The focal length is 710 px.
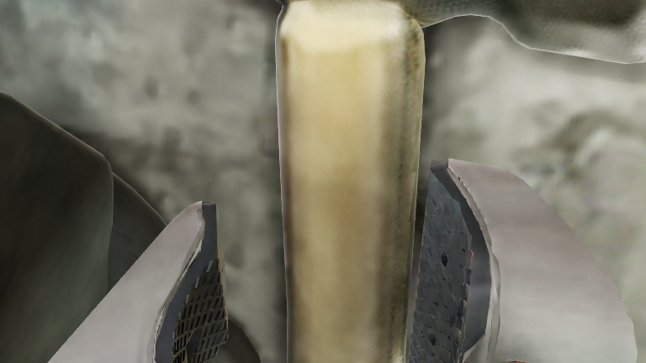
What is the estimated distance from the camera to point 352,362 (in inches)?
5.69

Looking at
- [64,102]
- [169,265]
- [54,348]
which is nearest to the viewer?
[169,265]

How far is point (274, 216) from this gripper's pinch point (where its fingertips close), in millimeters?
28

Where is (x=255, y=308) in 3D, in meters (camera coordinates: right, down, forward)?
(-0.016, 0.030, 0.170)

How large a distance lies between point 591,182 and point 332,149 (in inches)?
2.05

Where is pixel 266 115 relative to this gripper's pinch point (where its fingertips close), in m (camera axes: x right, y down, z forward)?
(-0.012, -0.020, 0.017)

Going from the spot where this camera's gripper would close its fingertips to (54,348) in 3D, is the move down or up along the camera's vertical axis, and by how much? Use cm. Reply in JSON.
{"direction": "down", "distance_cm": 2.5}

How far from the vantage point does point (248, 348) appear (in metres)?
0.169

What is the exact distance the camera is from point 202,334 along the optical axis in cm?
11.4

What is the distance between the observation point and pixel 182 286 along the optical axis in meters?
0.106

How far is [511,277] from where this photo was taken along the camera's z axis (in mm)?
84

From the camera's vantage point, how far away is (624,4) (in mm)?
102

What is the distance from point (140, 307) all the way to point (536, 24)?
7.3cm

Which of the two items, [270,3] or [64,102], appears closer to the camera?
[270,3]

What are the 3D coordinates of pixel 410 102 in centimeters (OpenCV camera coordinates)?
(1.5, -1.3, 11.9)

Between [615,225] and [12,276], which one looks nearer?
[12,276]

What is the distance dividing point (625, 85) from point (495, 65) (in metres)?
0.023

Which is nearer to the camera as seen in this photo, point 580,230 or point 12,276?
point 12,276

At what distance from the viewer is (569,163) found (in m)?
0.138

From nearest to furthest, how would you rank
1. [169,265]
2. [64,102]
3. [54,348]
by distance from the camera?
[169,265] → [54,348] → [64,102]

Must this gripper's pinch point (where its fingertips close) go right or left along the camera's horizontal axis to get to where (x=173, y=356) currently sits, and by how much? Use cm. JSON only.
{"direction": "left", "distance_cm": 2.0}

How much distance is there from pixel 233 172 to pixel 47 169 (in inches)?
1.81

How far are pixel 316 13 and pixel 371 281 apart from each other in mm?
51

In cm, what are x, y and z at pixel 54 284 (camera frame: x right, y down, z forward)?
(-4.9, 1.9, 12.9)

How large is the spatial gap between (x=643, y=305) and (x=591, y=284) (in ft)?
0.240

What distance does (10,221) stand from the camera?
0.110m

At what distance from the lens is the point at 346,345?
5.64 inches
